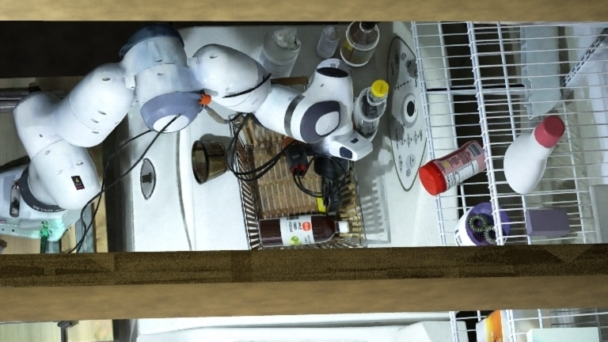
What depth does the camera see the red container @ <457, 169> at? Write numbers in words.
three hundred fifty-eight centimetres
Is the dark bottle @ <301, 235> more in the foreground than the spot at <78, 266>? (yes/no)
no
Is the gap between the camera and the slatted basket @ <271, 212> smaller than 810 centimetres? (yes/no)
yes
